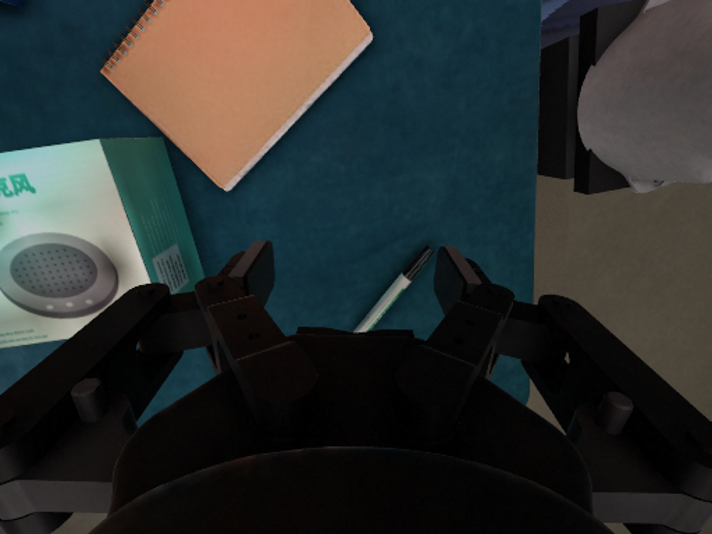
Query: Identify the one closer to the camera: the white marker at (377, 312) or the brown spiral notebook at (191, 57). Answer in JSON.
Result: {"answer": "brown spiral notebook"}
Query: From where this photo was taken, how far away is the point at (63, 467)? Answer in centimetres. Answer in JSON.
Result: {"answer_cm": 6}
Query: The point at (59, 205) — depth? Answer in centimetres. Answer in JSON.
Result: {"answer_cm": 28}
